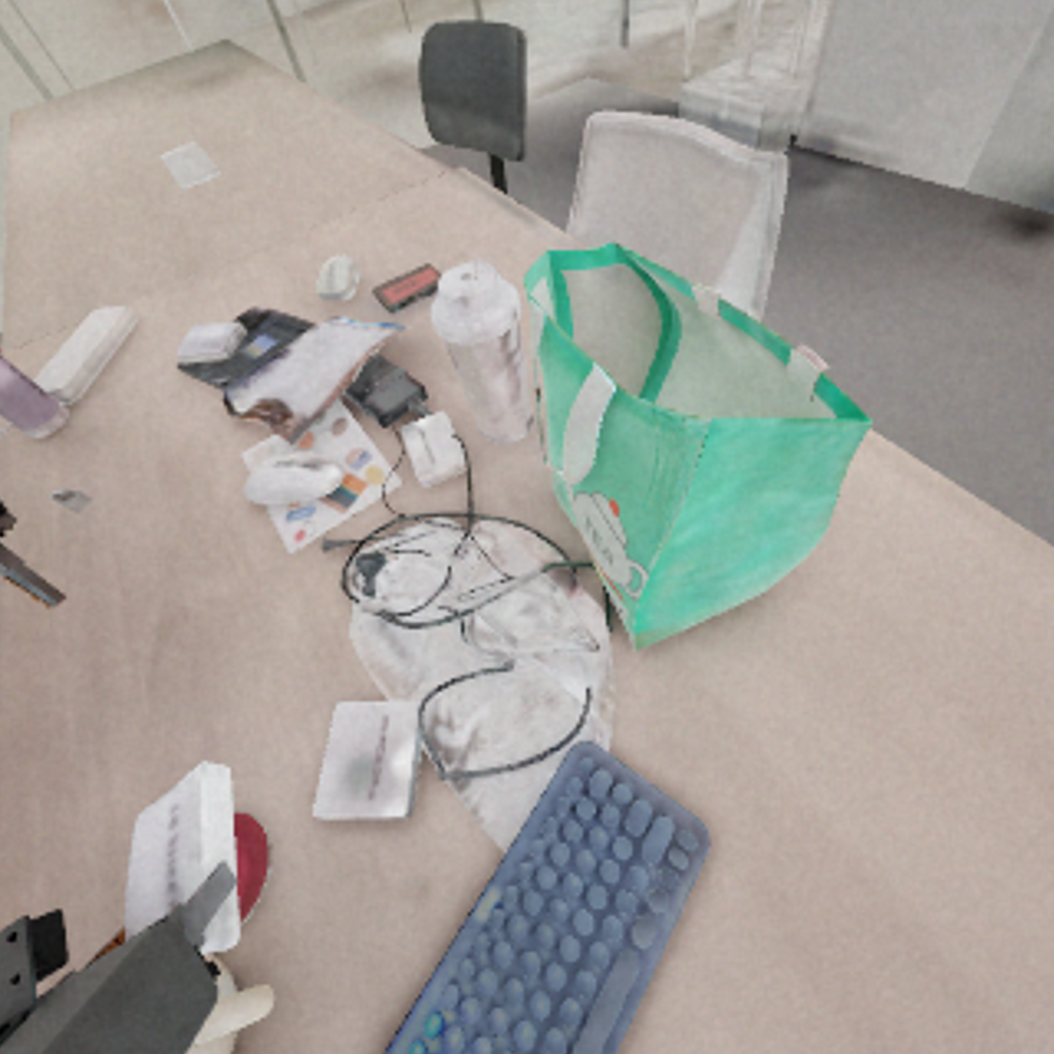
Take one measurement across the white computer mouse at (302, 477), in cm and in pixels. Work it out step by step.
True size ≈ 11.7 cm
Edges: (247, 477), (342, 477)
Size in the image = 342 - 247 = 95 px
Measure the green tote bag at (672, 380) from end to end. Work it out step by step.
True size ≈ 32.1 cm
Edges: (603, 246), (777, 580)
Size in the image = √((777 - 603)² + (580 - 246)²) = 377 px
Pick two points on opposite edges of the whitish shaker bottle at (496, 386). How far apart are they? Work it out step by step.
True size ≈ 7.3 cm
Edges: (465, 394), (526, 380)
Size in the image = √((526 - 465)² + (394 - 380)²) = 63 px
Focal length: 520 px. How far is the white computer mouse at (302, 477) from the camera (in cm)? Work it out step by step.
Depth = focal length · true size / size in the image = 520 · 11.7 / 95 = 64.0 cm
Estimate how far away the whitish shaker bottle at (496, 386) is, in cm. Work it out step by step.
Depth = focal length · true size / size in the image = 520 · 7.3 / 63 = 60.3 cm
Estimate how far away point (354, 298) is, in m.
0.915
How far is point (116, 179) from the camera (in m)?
1.481
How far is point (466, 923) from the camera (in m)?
0.373
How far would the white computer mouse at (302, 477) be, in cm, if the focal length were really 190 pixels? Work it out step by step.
Depth = focal length · true size / size in the image = 190 · 11.7 / 95 = 23.4 cm
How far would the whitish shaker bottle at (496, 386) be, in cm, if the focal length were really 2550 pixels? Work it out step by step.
Depth = focal length · true size / size in the image = 2550 · 7.3 / 63 = 295.5 cm
